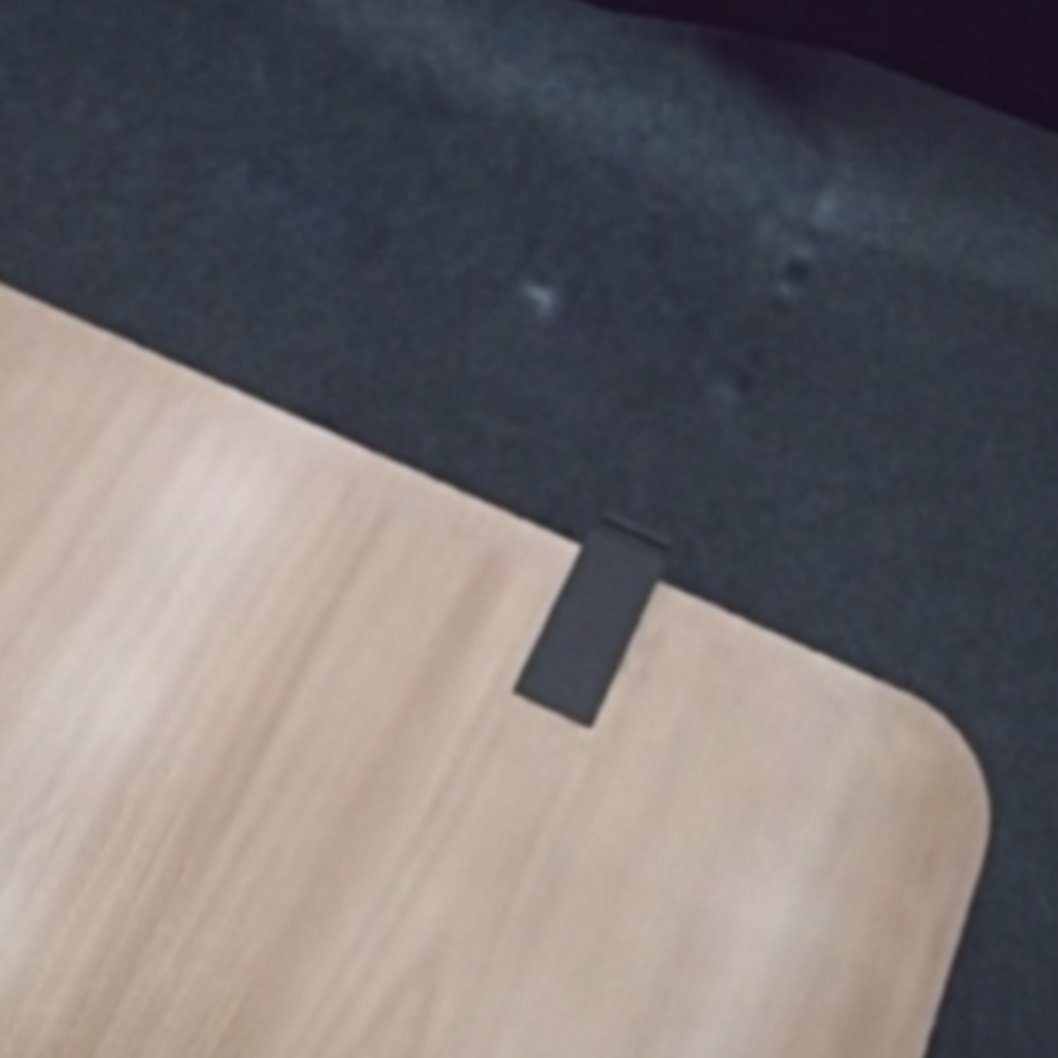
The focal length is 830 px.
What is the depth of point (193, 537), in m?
0.20
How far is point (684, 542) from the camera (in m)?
0.83
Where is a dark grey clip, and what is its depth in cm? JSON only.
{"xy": [565, 672], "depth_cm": 19.9}
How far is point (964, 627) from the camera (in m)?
0.83
